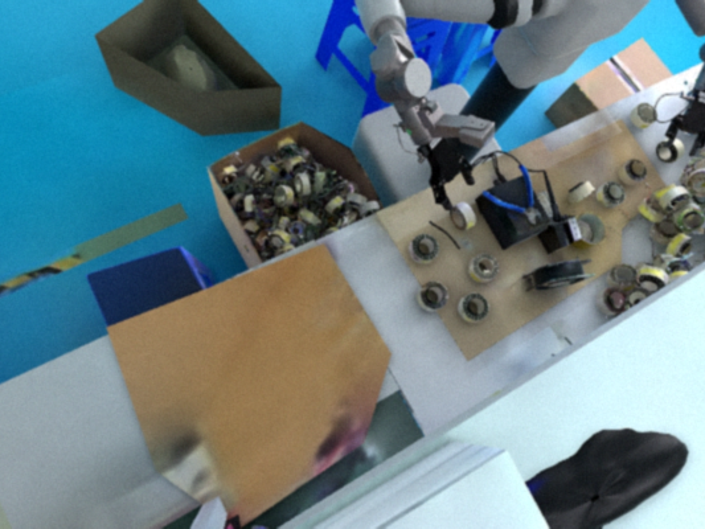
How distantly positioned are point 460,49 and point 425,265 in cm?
124.1

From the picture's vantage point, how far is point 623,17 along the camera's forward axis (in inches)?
44.55

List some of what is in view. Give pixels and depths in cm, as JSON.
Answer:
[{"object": "motor stator", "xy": [631, 283], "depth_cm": 132.0}, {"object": "brown cardboard sheet", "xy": [278, 347], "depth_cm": 117.5}]

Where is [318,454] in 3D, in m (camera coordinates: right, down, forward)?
(-0.073, 0.405, 1.131)

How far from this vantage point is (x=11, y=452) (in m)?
1.036

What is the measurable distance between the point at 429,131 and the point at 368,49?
1519 mm

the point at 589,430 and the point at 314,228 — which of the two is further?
the point at 314,228

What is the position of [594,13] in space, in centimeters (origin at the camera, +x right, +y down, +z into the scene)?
(47.4, -49.0, 103.4)

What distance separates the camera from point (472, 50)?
7.137ft

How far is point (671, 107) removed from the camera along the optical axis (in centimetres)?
156.4

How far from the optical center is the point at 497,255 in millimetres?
1333

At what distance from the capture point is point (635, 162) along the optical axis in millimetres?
1437

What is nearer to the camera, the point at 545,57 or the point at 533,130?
the point at 545,57

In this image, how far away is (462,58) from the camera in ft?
7.129

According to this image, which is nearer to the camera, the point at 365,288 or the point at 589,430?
the point at 589,430

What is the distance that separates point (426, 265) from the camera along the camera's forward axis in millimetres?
1291

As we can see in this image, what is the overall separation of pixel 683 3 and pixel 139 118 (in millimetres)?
1808

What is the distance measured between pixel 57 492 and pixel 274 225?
955 millimetres
